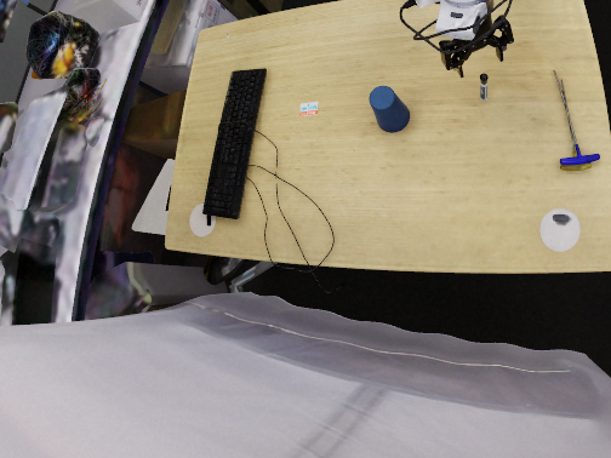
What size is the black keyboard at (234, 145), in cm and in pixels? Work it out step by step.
True size ≈ 43.9 cm
Endpoints: (221, 216), (249, 69)
Size in pixels = √((249 − 221)² + (216 − 69)²) = 150 px
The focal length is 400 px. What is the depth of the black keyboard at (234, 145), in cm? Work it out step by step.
Depth = focal length × true size / size in pixels = 400 × 43.9 / 150 = 117.1 cm
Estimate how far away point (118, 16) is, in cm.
124.9
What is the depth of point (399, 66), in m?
1.006
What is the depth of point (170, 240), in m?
1.153
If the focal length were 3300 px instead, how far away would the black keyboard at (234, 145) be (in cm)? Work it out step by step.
Depth = focal length × true size / size in pixels = 3300 × 43.9 / 150 = 965.8 cm
